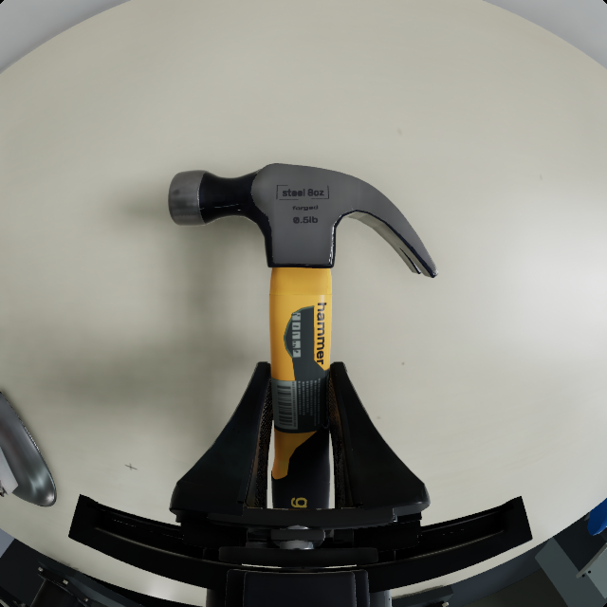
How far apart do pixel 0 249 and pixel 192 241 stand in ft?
0.600

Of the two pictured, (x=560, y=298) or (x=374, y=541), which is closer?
(x=374, y=541)

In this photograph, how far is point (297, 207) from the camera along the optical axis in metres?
0.102

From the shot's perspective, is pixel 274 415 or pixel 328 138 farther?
pixel 328 138

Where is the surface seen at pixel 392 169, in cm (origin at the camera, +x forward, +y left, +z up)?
(14.7, -4.9, 7.5)

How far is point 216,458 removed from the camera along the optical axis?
8.1 centimetres

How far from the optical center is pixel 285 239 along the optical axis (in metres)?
0.105

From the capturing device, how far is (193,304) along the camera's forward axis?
0.158 meters

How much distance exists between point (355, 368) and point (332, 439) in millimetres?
57

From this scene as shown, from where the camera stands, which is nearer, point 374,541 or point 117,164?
point 374,541

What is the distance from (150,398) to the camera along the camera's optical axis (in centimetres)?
17.0

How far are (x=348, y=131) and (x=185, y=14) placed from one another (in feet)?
0.481

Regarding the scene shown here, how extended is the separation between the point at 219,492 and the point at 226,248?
0.394ft

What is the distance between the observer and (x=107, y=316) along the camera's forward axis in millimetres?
158

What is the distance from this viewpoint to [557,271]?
0.532ft

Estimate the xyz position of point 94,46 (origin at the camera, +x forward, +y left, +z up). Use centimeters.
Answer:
(11.6, 15.4, 18.9)

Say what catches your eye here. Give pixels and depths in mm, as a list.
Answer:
- silver metal plate (13, 440): 161 mm

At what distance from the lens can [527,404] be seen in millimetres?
184
